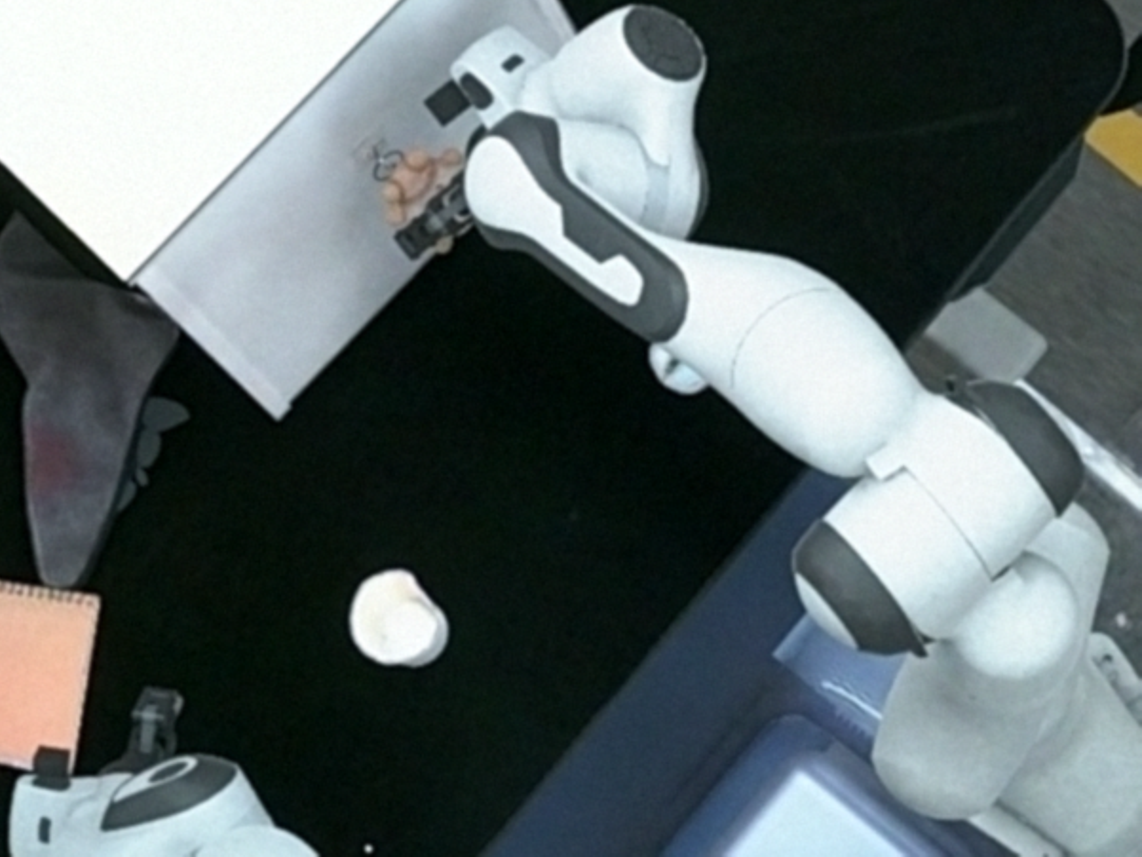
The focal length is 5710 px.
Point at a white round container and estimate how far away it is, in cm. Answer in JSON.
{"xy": [396, 614], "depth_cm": 467.9}
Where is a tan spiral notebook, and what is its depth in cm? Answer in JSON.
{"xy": [12, 639], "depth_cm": 472.8}
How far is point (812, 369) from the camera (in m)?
3.91
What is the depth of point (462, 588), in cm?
468.2
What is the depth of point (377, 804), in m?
4.65
